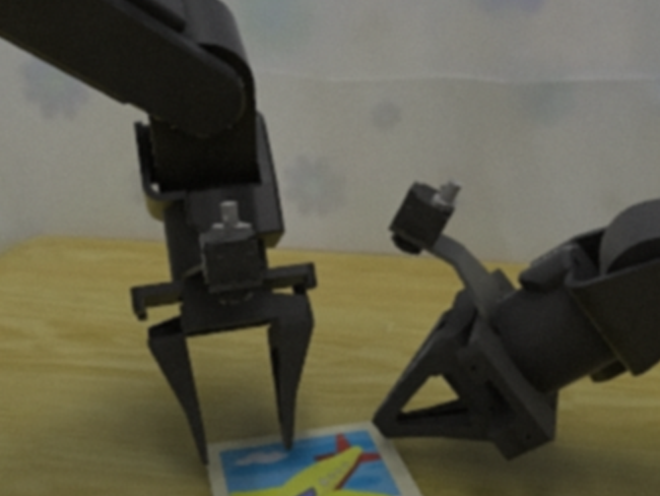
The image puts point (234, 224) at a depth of 398 millimetres.
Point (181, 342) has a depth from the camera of 444 millimetres.
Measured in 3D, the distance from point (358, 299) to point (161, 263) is 208 millimetres.
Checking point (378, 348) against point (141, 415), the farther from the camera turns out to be point (378, 348).
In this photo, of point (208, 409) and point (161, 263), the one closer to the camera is point (208, 409).
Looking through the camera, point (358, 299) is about 708 millimetres away.
